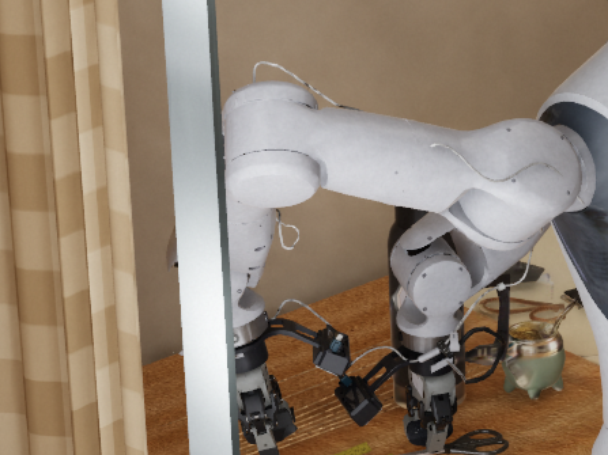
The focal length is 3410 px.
**Estimate how far from the lens the green mate cup at (542,370) is.**
about 4.40 meters

**Depth of the black handled scissors at (461,446) from the viewer?**
about 4.24 meters

**How far off is the spot at pixel (328,219) from whoever took this picture?**
about 4.80 meters

**Find the distance between the spot at pixel (136,205) and the camera.**
about 4.57 meters

**Which of the spot at pixel (430,257) and the spot at pixel (522,97) is the camera farther from?**
the spot at pixel (522,97)

**Quick one: depth of the spot at pixel (268,45)?**
about 4.64 meters

**Depth of the spot at pixel (187,52) from the viewer?**
about 3.23 meters

**Let me know the depth of the spot at pixel (316,4).**
about 4.68 meters

